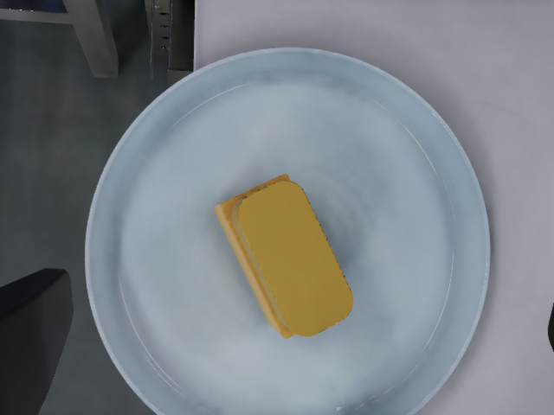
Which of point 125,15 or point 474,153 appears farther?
point 125,15

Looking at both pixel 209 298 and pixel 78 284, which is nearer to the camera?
pixel 209 298

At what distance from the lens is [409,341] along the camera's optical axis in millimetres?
297

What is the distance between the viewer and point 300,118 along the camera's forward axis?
11.46 inches

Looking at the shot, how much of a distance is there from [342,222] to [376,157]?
0.036m

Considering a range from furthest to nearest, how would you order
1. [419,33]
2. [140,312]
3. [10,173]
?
1. [10,173]
2. [419,33]
3. [140,312]

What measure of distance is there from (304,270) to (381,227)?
0.262ft

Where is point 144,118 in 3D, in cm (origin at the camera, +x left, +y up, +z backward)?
(5.7, 3.8, -26.2)

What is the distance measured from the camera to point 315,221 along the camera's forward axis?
23.1cm

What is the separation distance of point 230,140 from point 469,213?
0.120 metres

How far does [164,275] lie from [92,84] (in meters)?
0.820

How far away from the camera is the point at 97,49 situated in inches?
34.25

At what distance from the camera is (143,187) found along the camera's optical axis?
27.7 cm

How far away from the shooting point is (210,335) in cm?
28.1

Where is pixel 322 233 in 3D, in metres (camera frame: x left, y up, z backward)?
(-0.017, -0.010, -0.231)

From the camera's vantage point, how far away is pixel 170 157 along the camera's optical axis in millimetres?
280

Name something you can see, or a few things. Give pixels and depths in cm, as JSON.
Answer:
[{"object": "yellow block", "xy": [298, 277], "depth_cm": 22.9}]

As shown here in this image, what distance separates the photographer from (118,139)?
102.1 centimetres
